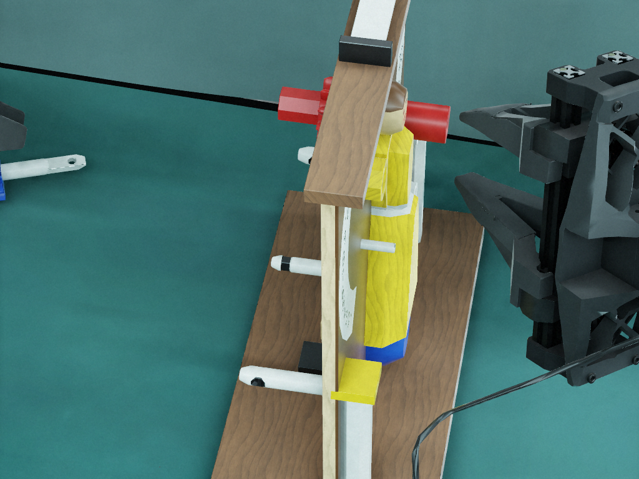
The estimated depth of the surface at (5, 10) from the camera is 1.293 m.
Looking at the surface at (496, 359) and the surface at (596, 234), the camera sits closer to the surface at (596, 234).
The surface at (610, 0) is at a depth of 1.174 m.
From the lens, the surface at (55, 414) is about 1.123 m away.
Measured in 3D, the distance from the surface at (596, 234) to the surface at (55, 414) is 0.377 m.
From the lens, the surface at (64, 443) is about 1.109 m away.
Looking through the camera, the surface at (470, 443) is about 1.107 m away.
